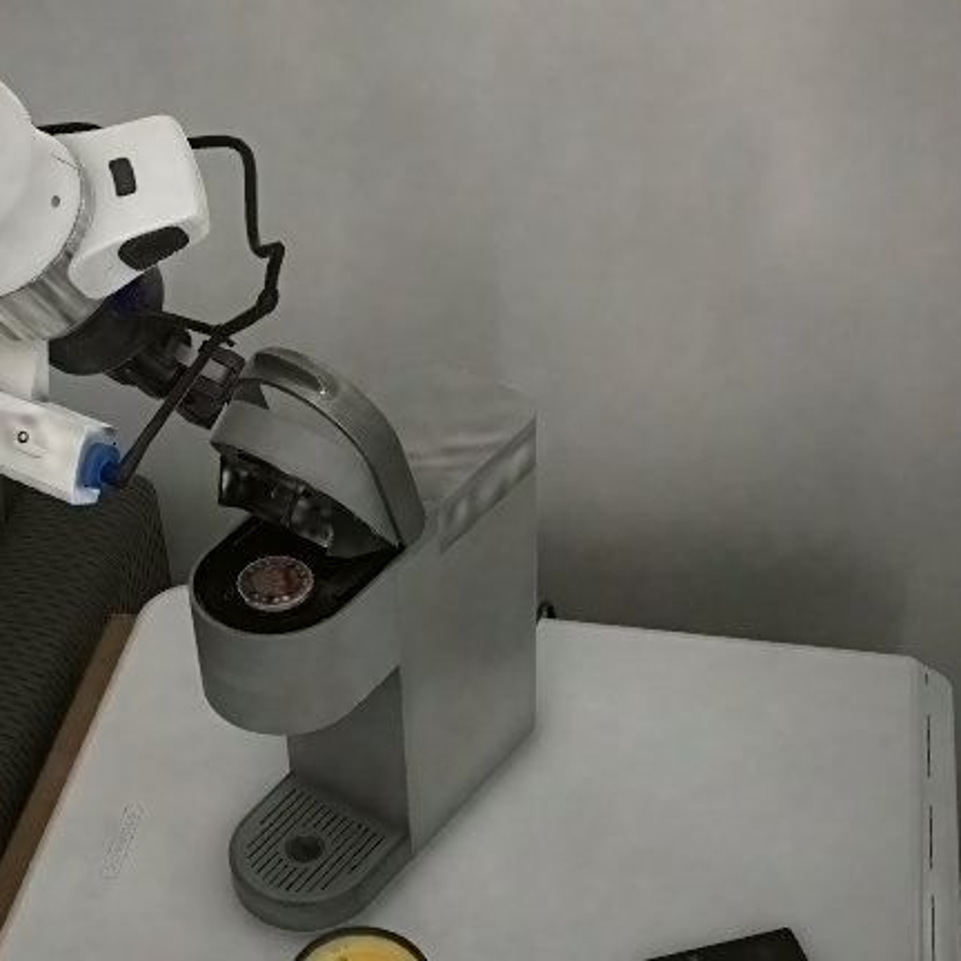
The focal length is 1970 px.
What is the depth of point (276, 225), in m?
1.67
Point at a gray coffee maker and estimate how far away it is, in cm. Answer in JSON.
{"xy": [450, 648], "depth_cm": 131.0}
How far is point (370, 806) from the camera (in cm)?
138.1
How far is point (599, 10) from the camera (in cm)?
146.8
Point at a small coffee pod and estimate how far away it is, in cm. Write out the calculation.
Position in the image: (270, 586)
Edge pixels: (238, 583), (310, 583)
Size in the image = 310 - 238 = 72 px
Actual size ≈ 4.5 cm
Distance from the camera = focal length * actual size / size in the image = 1970 * 4.5 / 72 = 123.1 cm
